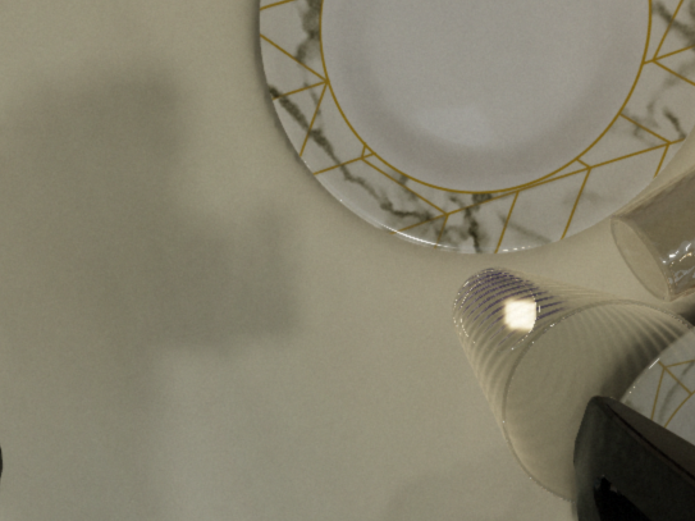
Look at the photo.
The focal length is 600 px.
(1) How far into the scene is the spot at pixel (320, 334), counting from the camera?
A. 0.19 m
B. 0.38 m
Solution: B. 0.38 m
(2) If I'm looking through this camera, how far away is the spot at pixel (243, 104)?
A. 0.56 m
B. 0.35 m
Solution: B. 0.35 m
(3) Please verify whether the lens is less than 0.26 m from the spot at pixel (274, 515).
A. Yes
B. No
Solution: B. No
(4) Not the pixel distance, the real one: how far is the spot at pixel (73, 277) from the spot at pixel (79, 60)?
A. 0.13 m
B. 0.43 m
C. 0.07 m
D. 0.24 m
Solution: A. 0.13 m
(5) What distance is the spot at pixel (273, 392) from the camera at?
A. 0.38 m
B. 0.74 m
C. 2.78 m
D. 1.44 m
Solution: A. 0.38 m
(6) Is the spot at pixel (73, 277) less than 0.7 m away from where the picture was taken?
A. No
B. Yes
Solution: B. Yes
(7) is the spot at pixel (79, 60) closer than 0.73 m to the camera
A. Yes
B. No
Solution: A. Yes
